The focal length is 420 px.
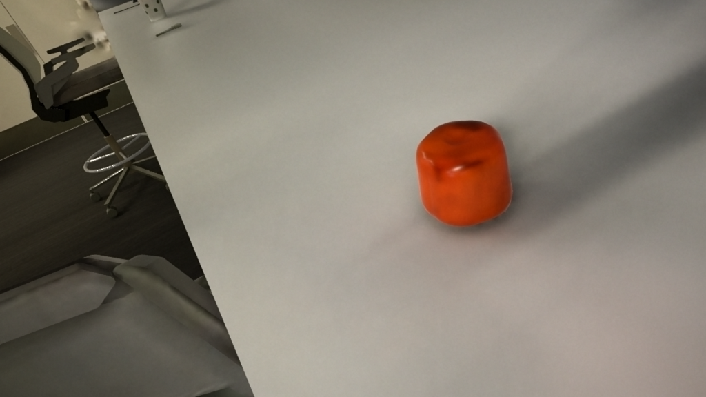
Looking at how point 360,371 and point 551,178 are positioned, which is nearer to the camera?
point 360,371

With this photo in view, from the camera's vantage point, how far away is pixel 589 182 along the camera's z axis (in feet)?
0.802

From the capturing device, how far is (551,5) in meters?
0.497

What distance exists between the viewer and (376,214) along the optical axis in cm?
27.5

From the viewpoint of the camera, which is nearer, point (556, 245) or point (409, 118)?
point (556, 245)

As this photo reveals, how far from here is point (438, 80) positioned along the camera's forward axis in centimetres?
41.5

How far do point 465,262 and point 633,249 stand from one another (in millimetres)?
79

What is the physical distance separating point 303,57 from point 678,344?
555 mm

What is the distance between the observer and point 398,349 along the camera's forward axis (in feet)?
0.631

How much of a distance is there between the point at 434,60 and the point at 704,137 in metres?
0.269

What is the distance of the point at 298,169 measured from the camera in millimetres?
350

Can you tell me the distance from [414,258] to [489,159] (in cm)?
6.7

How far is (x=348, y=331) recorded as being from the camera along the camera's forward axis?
20.8cm

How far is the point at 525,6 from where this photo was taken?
0.520m

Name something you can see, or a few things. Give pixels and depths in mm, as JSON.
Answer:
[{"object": "orange-red toy pepper", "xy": [476, 180], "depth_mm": 219}]

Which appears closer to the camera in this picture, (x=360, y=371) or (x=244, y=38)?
(x=360, y=371)

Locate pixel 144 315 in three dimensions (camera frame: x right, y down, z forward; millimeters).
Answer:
(-158, 88, 317)

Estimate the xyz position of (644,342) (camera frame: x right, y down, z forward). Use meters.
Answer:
(0.115, 0.057, 0.165)
